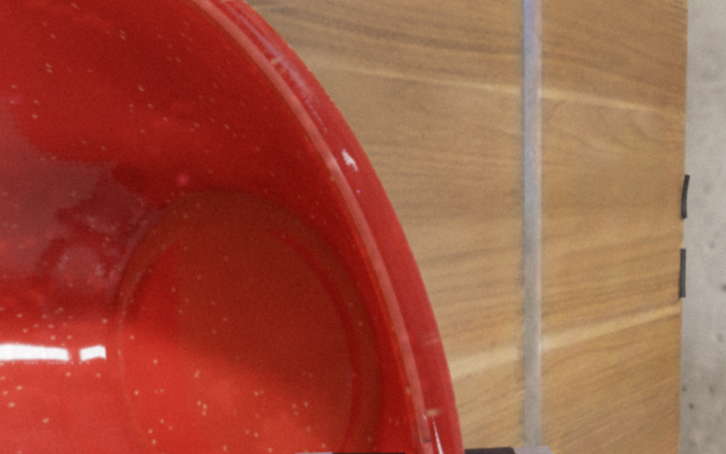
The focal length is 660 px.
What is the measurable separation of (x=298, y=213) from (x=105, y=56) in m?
0.05

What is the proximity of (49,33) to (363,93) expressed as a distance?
0.23 meters

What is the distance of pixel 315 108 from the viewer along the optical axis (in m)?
0.08

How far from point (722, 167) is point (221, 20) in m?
0.58

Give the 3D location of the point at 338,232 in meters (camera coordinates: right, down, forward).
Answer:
(-0.005, 0.001, 0.131)

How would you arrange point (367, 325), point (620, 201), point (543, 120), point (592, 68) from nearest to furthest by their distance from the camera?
point (367, 325) < point (543, 120) < point (592, 68) < point (620, 201)

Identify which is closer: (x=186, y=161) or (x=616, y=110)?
(x=186, y=161)

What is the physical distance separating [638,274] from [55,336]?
0.47m

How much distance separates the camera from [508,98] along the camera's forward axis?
41.7 centimetres

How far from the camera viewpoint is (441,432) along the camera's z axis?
0.07 meters

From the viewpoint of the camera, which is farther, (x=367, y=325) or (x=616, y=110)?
(x=616, y=110)

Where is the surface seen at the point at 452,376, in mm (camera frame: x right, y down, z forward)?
(54, 90, 394)

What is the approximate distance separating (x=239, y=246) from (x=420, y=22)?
0.25 metres

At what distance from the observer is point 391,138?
35.7 centimetres

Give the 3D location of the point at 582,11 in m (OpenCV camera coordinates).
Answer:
(0.156, -0.153, 0.464)

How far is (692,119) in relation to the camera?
576 mm

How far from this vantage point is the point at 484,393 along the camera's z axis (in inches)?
16.26

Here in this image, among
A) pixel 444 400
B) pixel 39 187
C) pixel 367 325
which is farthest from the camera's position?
pixel 39 187

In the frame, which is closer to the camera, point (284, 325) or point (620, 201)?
point (284, 325)

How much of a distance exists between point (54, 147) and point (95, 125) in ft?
0.04

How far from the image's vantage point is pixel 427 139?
1.225 feet

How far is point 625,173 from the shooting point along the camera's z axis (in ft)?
1.67

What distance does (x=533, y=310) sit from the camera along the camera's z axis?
0.44 m
